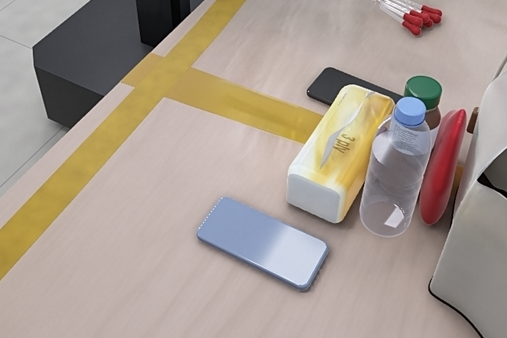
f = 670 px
width (the clear water bottle at (400, 158)) - 0.064m.
the yellow tissue box/the clear water bottle at (400, 158) closer to camera - The clear water bottle.
camera-to-red pouch distance - 0.777m.
the red pouch at (440, 179) / the yellow tissue box at (335, 149) distance - 0.136m.
